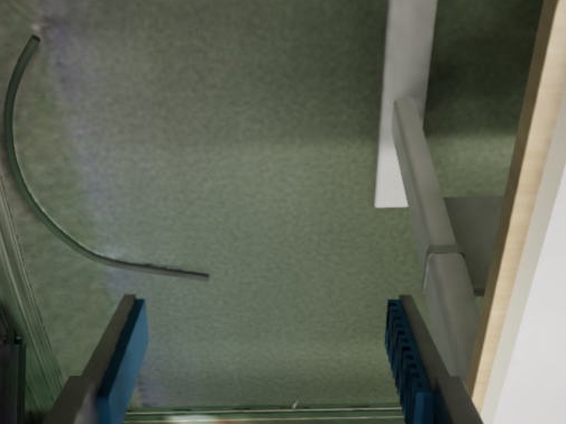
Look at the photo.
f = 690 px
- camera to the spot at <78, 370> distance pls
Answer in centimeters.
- Looks like 136.5 centimeters.
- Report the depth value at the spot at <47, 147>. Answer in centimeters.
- Approximately 104.0 centimeters.
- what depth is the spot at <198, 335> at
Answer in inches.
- It's roughly 51.5 inches from the lens.
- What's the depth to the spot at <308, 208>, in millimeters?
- About 1123 millimeters from the camera.
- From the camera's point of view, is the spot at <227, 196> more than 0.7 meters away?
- yes
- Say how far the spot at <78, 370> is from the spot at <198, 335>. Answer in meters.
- 0.266 meters or so.
